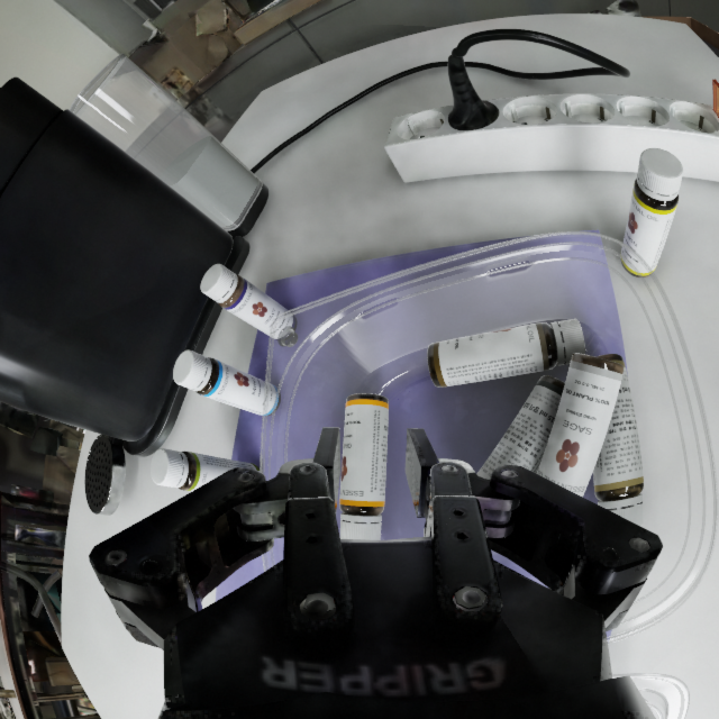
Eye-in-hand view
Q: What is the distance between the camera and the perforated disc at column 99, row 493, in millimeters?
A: 280
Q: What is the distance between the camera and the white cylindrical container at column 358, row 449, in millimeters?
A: 172
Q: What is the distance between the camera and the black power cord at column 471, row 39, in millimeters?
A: 134
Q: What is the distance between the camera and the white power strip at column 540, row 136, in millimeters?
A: 178
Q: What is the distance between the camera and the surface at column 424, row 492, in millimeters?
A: 113
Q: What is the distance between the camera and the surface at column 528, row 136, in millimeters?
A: 182
